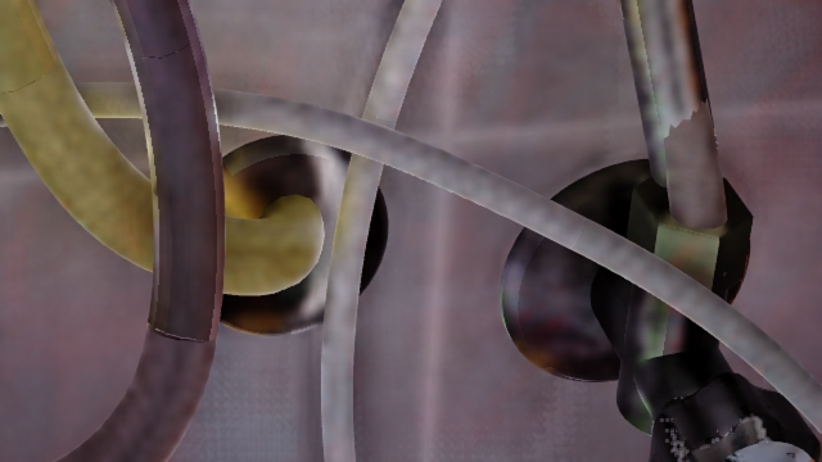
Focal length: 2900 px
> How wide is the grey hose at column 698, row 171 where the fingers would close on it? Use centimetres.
1.0 cm
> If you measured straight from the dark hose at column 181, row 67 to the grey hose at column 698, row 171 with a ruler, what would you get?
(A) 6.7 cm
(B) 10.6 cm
(B) 10.6 cm
